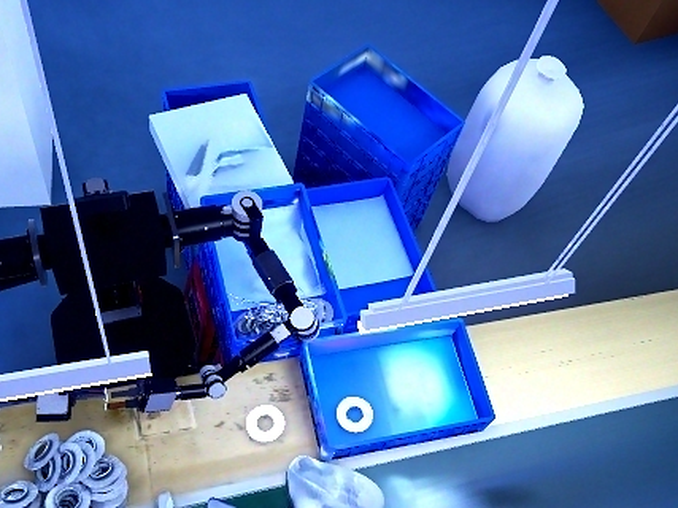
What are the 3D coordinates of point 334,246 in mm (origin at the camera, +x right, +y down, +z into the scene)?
(-20, -30, 3098)

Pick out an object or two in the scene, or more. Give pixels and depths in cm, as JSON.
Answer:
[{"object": "blue crate", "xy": [331, 134], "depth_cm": 338.3}]

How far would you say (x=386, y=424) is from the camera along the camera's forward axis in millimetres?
2591

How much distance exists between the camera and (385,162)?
3217mm

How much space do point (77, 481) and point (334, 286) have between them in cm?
102.7

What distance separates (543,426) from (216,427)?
1.17 metres

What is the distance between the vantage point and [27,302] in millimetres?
3396

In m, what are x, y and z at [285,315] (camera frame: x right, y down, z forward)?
(-0.189, 0.215, 2.626)

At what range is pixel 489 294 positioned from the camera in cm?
149.0

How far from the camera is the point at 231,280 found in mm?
2711

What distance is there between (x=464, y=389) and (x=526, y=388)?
9.64 inches

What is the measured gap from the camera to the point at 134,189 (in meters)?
3.80

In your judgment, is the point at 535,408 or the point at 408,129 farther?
the point at 408,129

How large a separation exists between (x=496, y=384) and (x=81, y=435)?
4.727 feet

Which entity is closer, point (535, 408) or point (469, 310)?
point (469, 310)

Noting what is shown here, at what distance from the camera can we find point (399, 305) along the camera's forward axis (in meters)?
1.45

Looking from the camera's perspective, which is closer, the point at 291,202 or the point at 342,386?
the point at 342,386

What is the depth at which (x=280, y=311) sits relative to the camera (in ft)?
8.57
